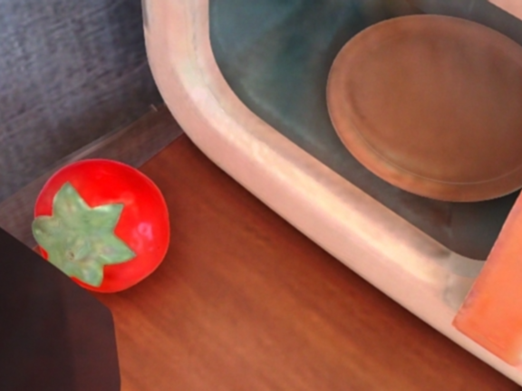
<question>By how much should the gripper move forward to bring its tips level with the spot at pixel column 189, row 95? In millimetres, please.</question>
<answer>171 mm</answer>
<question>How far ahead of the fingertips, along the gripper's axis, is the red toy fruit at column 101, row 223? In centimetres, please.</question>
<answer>12.0 cm</answer>
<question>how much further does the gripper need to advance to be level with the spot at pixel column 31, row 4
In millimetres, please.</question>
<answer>171 mm</answer>
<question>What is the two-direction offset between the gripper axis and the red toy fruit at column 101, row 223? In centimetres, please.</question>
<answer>left 7.3 cm / down 3.3 cm</answer>
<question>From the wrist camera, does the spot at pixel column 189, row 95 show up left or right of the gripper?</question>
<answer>left</answer>
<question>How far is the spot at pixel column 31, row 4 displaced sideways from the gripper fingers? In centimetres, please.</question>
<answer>left 10.5 cm</answer>
